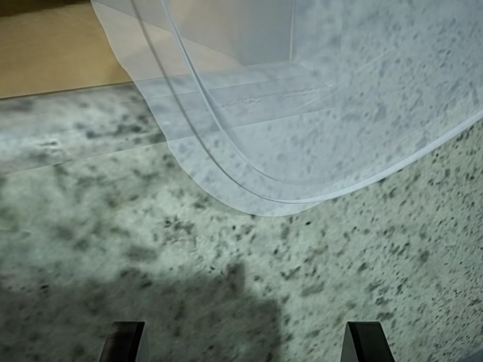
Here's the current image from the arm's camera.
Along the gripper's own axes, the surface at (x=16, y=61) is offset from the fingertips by 15 cm to the left, 1 cm up and 27 cm forward.
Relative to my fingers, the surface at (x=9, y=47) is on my left.
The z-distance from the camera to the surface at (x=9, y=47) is 39 cm.
